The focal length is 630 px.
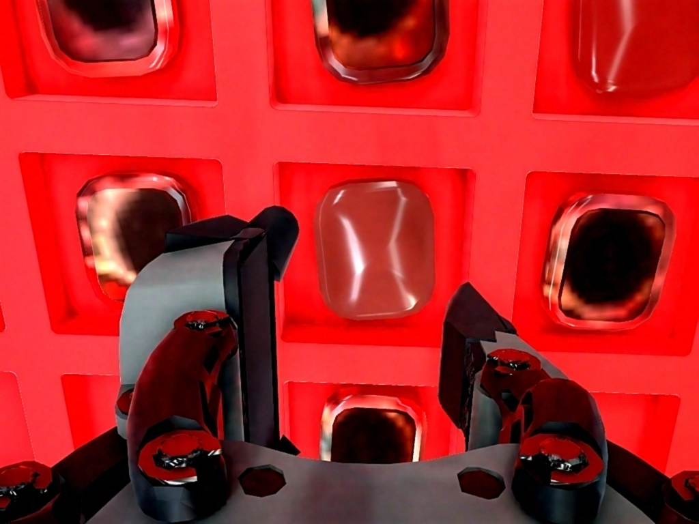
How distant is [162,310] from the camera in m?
0.11

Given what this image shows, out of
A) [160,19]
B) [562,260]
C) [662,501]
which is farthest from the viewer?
[562,260]

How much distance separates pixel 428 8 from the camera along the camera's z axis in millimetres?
148

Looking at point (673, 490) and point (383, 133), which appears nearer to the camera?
point (673, 490)

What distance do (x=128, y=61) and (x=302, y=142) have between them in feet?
0.15

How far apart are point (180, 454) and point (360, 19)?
0.12 metres

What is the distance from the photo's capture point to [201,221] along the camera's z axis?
121mm

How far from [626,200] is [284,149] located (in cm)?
9.0

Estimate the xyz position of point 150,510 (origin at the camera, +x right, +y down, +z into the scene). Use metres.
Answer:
(-0.021, 0.026, 0.067)

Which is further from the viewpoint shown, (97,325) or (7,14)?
(97,325)

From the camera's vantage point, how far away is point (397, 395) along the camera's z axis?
0.622 feet

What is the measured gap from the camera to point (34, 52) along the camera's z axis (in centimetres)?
16.1

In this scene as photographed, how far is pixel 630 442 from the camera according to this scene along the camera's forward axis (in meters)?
0.20

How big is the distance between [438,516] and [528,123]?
11.1 centimetres

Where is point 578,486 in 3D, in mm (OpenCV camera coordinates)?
(24, 24, 66)

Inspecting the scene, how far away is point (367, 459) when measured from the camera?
0.19 m

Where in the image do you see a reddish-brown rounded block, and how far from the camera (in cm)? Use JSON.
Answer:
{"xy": [390, 273], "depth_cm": 17.2}

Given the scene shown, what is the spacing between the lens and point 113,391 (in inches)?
7.77
